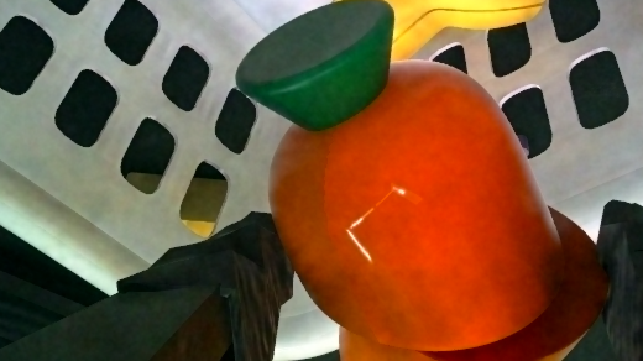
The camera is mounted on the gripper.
| pixel (32, 5) left/right of gripper | Left. |
| TCP approach offset of pixel (32, 5) | 12.8 centimeters. |
